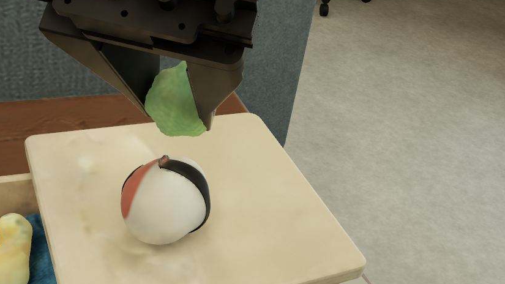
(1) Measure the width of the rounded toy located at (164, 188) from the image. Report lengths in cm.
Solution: roughly 4 cm
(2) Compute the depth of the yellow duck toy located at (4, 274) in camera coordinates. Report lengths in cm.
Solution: roughly 29 cm
